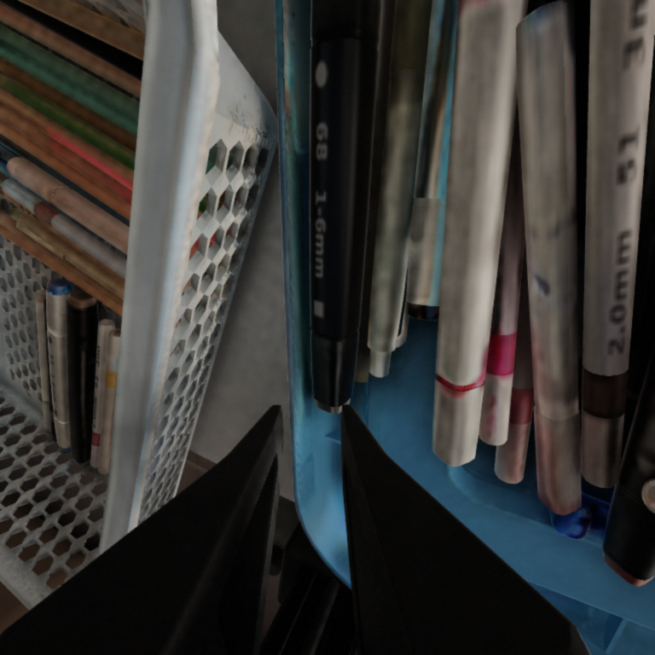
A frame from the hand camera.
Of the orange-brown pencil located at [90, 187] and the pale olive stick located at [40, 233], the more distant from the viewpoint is the pale olive stick.
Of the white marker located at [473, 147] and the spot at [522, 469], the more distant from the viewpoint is the spot at [522, 469].
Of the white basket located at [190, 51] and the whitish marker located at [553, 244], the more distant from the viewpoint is the whitish marker.
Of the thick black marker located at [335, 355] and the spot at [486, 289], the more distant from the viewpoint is the thick black marker located at [335, 355].
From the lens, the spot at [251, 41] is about 13 cm away.
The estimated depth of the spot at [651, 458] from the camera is 9 cm.
